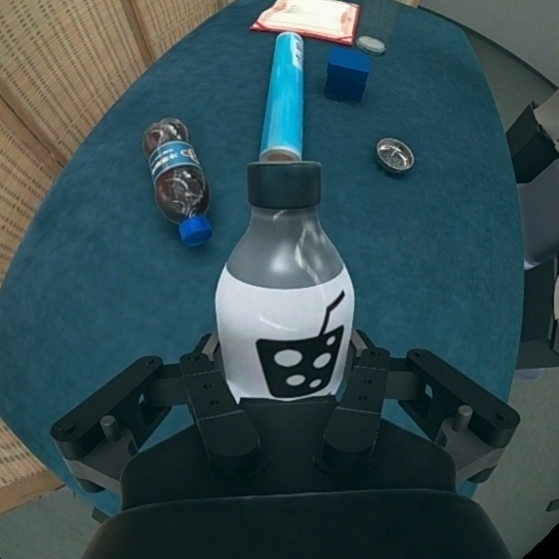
the bright blue long roll relative to the jaws, all three axes please
Report lengths in inches.
=> right 0.4 in; up 7.8 in; forward 6.8 in
Straight-line distance, gripper fingertips to the silver strainer? Report lengths in inches.
=> 11.7 in
how do i move the hand so it points straight at the dark cola bottle at [178, 183], left/right and up/down
Report lengths in inches.
=> left 3.8 in; up 4.0 in
Work out how far left or right the blue block is from the claw. Report lengths in inches.
=> right 4.3 in
How far should I advance the hand so its fingertips are level with the dark cola bottle at [178, 183]? Report lengths in inches.
=> 4.3 in
On the wrist camera, does the arm need to shift up or down to be pointed dead at the blue block?
=> up
